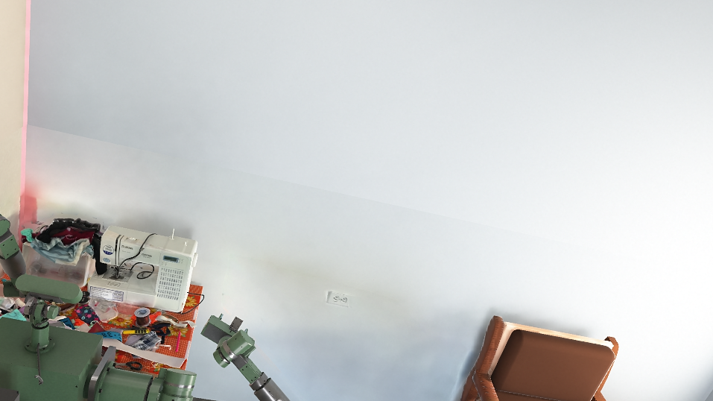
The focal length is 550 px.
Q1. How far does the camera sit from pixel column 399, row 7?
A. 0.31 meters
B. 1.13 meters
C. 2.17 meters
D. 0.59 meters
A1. C.

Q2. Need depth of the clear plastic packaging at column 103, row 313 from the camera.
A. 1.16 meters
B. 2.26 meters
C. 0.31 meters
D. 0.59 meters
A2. B.

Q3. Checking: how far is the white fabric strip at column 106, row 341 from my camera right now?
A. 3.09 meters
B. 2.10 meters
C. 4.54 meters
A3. B.

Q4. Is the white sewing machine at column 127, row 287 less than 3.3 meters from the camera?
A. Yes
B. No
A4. A.

